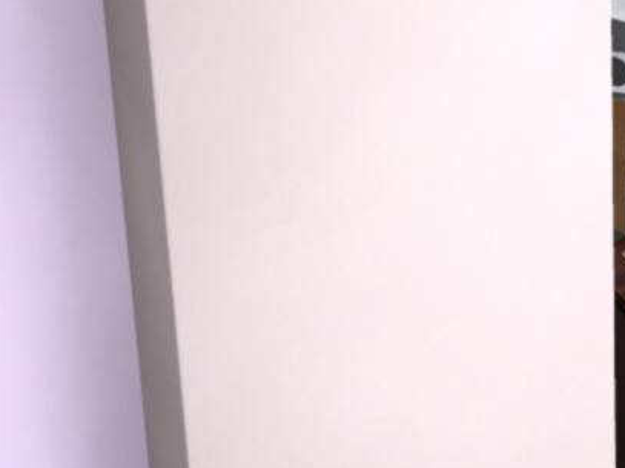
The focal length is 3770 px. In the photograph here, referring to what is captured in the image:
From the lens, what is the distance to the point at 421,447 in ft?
7.560

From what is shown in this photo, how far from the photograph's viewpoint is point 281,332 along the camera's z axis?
2.206m

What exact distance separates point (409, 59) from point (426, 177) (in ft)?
0.279

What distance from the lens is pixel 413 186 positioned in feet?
7.196

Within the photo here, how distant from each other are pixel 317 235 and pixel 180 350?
103 millimetres

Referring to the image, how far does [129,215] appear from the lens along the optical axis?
2184mm

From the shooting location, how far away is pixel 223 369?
220.1 centimetres

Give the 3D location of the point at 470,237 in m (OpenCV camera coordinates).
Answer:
(0.094, 0.002, 2.234)

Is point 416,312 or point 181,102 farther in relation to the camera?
point 416,312

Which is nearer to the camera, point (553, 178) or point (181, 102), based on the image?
point (181, 102)

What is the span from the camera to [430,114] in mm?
2171

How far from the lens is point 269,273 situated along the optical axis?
2.179 meters

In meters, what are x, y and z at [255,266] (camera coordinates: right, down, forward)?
(-0.033, 0.019, 2.172)

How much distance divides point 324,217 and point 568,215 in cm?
16.9

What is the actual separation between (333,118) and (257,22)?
9.0 centimetres

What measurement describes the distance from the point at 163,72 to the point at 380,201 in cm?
18.3

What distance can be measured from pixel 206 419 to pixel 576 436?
0.886 feet

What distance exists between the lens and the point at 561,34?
218.3 cm

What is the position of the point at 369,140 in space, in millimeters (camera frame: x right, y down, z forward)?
(33, -54, 2160)

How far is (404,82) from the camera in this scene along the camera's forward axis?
214.9cm

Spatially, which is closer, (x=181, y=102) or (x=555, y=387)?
(x=181, y=102)
